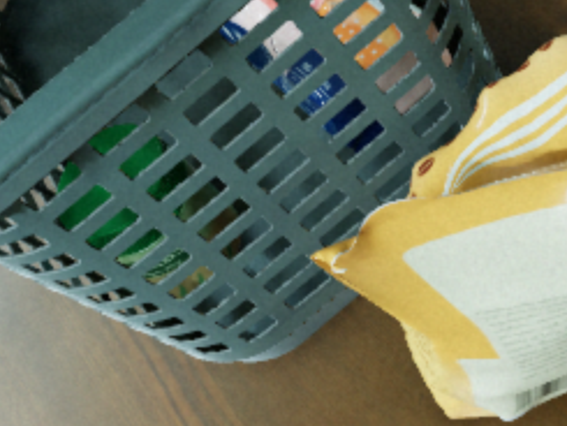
Comparing the grey plastic basket seen at x=107, y=26 and point x=535, y=399, the more distant object is the grey plastic basket seen at x=107, y=26.
Along the camera's viewing axis, point x=447, y=165 is 633 mm out.
Checking point x=195, y=253 against point x=223, y=140, the one with less depth is point x=195, y=253.
The distance separating point x=223, y=140 and the grey plastic basket seen at x=107, y=26 is roughly 146 mm.
